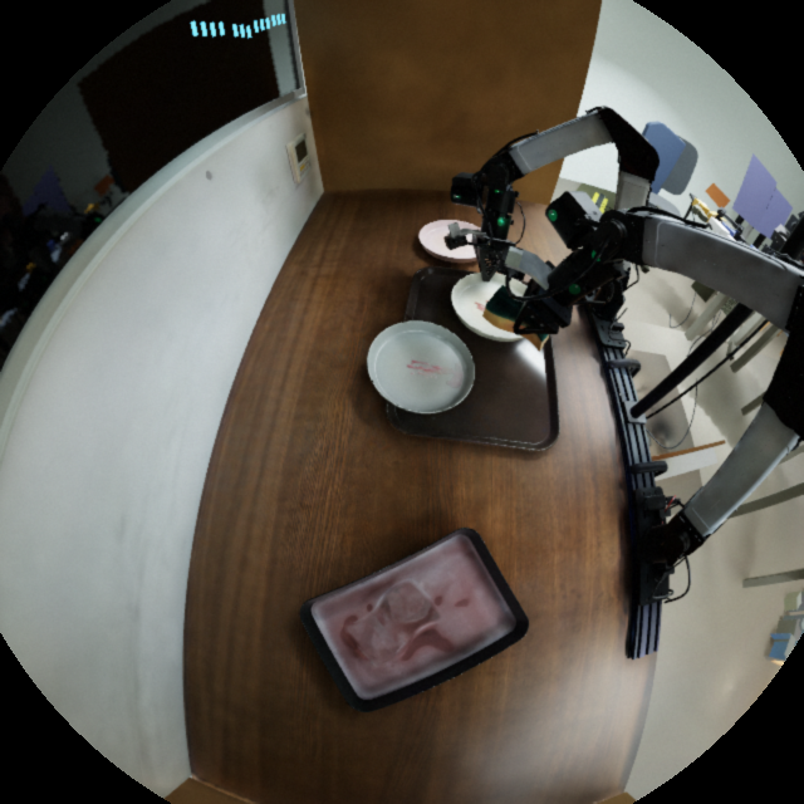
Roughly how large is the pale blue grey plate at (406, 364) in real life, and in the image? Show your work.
Physical size ≈ 18.4 cm
Edges: (368, 366), (474, 366)
Apparent size = 474 − 368 = 106 px
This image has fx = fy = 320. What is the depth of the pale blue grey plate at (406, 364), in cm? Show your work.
Depth = focal length × physical size ÷ apparent size = 320 × 18.4 ÷ 106 = 55.5 cm
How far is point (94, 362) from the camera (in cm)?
23.6
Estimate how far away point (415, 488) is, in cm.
46.9
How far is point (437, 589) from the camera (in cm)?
38.7
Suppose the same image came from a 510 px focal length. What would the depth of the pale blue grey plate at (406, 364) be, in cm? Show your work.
Depth = focal length × physical size ÷ apparent size = 510 × 18.4 ÷ 106 = 88.5 cm
